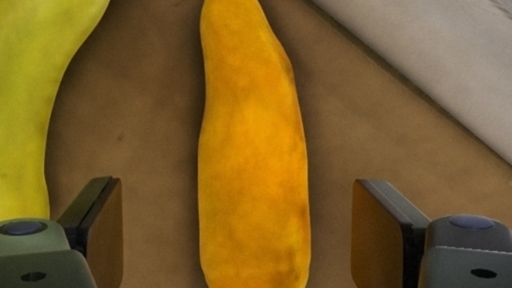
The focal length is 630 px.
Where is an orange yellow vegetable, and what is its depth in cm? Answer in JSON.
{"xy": [274, 229], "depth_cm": 18.0}
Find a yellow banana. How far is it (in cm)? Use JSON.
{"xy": [6, 119], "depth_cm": 16.9}
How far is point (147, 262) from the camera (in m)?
0.20
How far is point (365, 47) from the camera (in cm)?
23.7
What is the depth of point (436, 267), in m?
0.06
